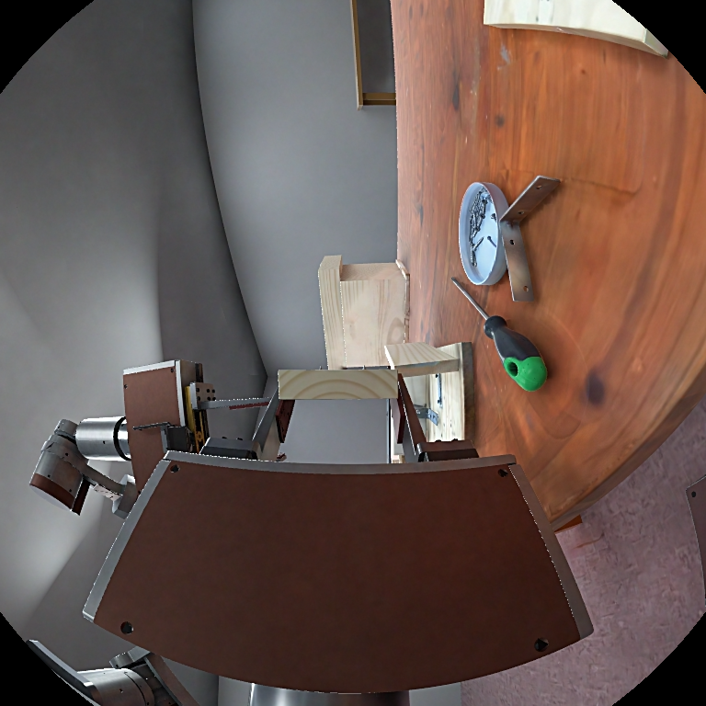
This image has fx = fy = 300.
To point the jaws dead-on at the white screw bowl near [491, 260], how much should they move horizontally and vertically in the gripper's own frame? (Unit: cm)
Right 13.2 centimetres, then up 7.6 centimetres

Measured only along the gripper's pointing direction, how far away from the fingertips is the white screw bowl near [491, 260]? (Unit: cm)
8.9 centimetres

